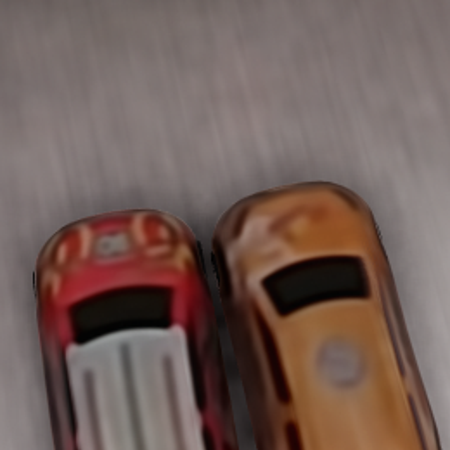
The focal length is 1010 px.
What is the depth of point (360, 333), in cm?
15.5
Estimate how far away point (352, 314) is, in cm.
15.6
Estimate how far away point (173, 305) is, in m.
0.16
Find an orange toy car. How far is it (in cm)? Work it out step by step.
Pixel: (289, 288)
Endpoints: (245, 394), (413, 352)
Size in pixels = sqrt((413 - 245)**2 + (394 - 352)**2) = 173 px
True size ~ 2.8 cm
Depth = focal length * true size / size in pixels = 1010 * 2.8 / 173 = 16.3 cm
